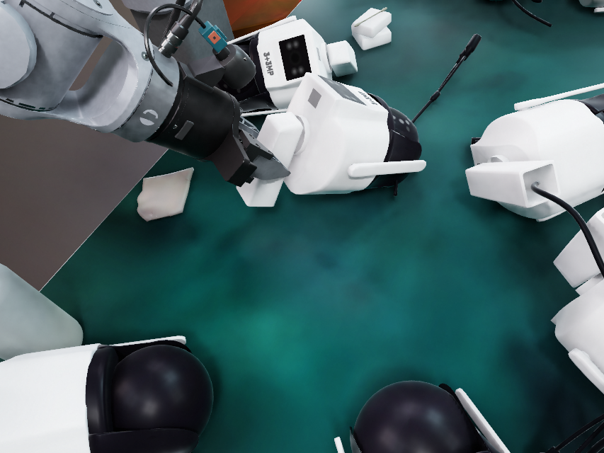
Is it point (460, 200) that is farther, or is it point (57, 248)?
point (57, 248)

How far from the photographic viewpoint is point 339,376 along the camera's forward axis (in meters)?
0.435

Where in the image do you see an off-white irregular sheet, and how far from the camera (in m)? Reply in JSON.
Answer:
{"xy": [152, 201], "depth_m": 0.615}

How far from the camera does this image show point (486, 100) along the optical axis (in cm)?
63.4

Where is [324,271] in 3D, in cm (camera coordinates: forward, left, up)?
(50.9, -2.6, -5.1)

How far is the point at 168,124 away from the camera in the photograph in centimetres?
35.6

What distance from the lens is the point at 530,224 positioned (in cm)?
50.1

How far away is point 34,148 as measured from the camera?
203.0cm

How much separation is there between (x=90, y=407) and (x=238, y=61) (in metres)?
0.293

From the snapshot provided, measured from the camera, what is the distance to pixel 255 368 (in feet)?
1.491

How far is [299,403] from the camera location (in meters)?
0.427

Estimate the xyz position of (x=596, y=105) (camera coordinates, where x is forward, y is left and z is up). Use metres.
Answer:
(0.442, -0.294, 0.121)

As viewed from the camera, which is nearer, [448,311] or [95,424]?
[95,424]

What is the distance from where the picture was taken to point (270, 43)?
1.968 feet

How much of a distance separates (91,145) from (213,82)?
182.6cm

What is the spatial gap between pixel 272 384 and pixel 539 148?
33.9 centimetres

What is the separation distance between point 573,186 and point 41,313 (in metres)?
0.531

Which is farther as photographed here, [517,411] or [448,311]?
[448,311]
